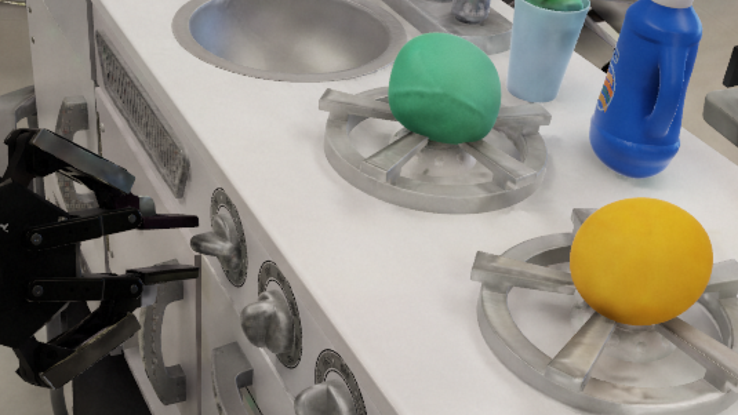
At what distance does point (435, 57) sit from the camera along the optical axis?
1.818 feet

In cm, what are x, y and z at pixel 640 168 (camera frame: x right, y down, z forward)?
(15.9, -2.3, 58.7)

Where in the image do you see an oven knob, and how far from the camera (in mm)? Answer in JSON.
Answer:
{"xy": [218, 241], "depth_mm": 579}

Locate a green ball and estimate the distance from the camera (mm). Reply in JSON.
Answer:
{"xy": [464, 80], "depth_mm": 551}

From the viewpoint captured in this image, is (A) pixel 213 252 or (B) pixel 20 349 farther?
(A) pixel 213 252

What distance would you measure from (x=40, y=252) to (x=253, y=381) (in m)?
0.153

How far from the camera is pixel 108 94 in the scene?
777 millimetres

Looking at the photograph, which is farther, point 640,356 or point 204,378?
point 204,378

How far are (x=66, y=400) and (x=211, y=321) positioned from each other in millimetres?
1045

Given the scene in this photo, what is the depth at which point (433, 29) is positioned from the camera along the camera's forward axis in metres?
0.733

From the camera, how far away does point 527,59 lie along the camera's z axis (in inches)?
25.81

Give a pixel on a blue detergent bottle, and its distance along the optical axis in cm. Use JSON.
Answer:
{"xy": [649, 55], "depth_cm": 55.8}

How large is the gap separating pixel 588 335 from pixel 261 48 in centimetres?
43.1

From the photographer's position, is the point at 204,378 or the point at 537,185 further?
the point at 204,378

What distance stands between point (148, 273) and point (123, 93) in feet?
0.734

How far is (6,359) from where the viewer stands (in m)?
1.675

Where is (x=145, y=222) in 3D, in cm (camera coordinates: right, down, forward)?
(-12.1, 0.8, 55.5)

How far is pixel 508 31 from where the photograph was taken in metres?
0.730

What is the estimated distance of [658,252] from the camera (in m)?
0.428

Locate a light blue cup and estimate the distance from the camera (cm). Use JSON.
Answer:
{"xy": [546, 47], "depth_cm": 64.6}

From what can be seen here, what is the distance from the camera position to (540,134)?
24.08 inches

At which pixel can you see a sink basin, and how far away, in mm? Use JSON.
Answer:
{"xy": [330, 39], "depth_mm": 791}
